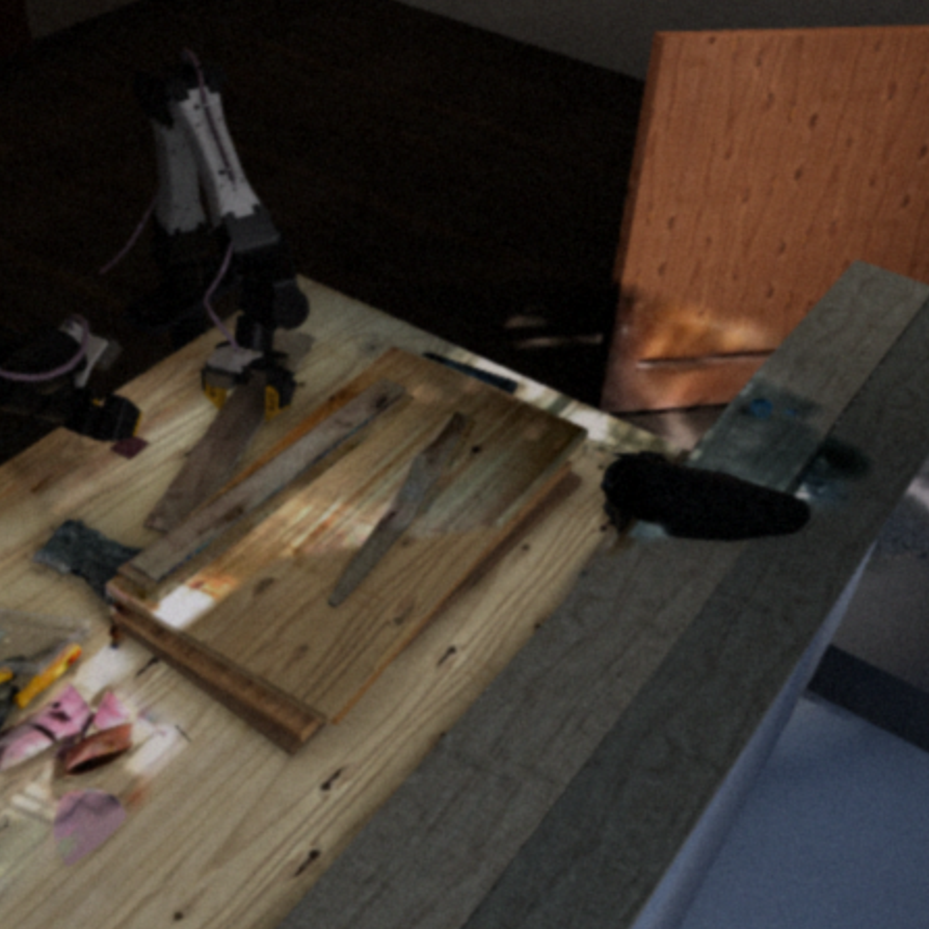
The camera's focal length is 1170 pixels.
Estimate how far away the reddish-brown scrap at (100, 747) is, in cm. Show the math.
True size ≈ 9.3 cm
Edges: (54, 771), (132, 732)
Size in pixels = √((132 − 54)² + (771 − 732)²) = 87 px
Distance = focal length × true size / size in pixels = 1170 × 9.3 / 87 = 125.1 cm
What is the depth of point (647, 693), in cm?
133.9
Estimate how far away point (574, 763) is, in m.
1.265
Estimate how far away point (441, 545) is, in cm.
145.7
